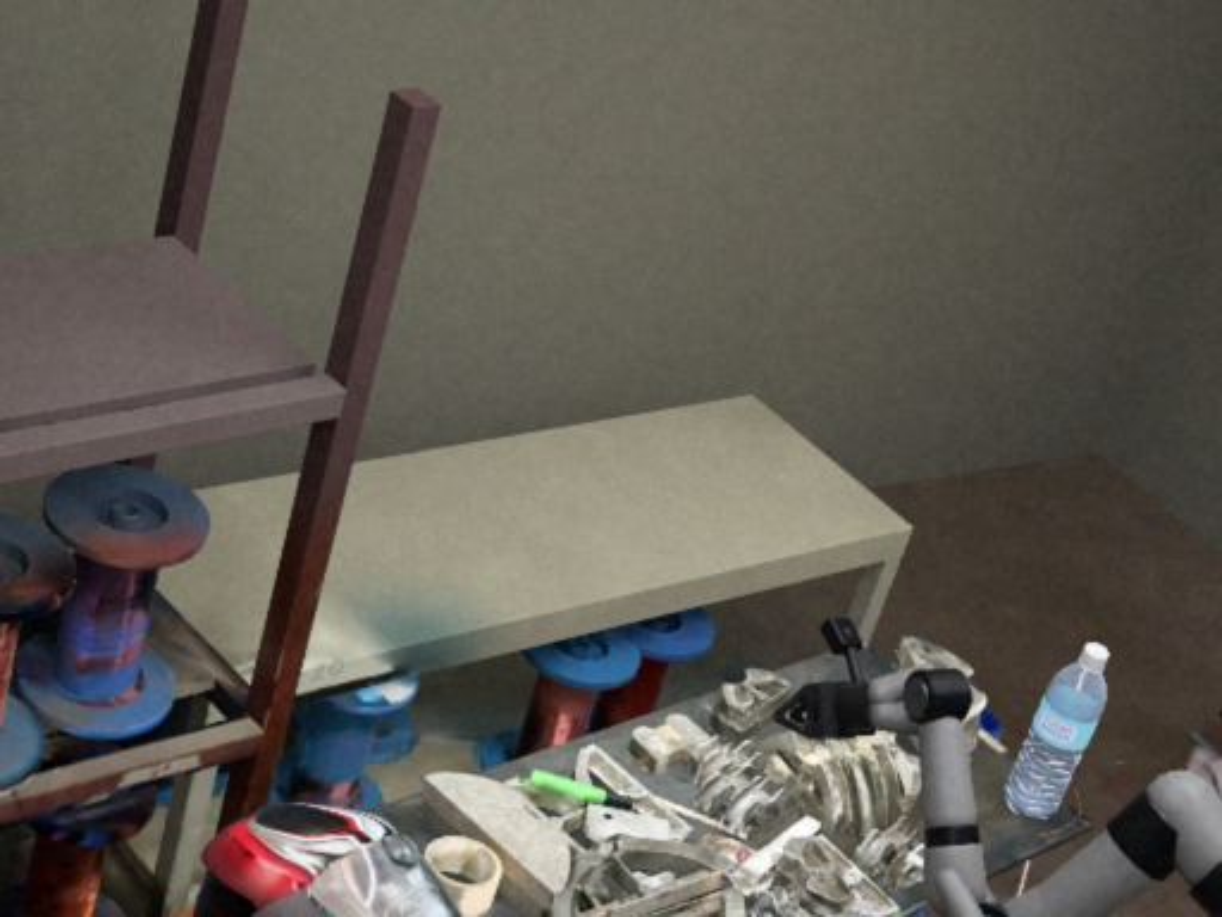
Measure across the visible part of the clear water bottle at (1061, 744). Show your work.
Physical size ~ 7.4 cm
Edge pixels: (1028, 729), (1080, 753)
Apparent size = sqrt((1080 - 1028)**2 + (753 - 729)**2) = 57 px
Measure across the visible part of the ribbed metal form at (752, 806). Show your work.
Physical size ~ 9.5 cm
Edge pixels: (721, 820), (787, 791)
Apparent size = sqrt((787 - 721)**2 + (820 - 791)**2) = 72 px
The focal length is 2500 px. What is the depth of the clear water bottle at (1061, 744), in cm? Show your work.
Depth = focal length * physical size / apparent size = 2500 * 7.4 / 57 = 324.6 cm
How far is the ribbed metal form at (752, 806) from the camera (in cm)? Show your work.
Depth = focal length * physical size / apparent size = 2500 * 9.5 / 72 = 329.9 cm
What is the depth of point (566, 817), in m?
3.040
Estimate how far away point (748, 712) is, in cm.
328.0
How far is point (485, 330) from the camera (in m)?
4.913
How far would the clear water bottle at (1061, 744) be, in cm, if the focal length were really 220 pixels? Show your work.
Depth = focal length * physical size / apparent size = 220 * 7.4 / 57 = 28.6 cm
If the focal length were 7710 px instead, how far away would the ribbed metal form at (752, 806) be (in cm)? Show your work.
Depth = focal length * physical size / apparent size = 7710 * 9.5 / 72 = 1017.3 cm
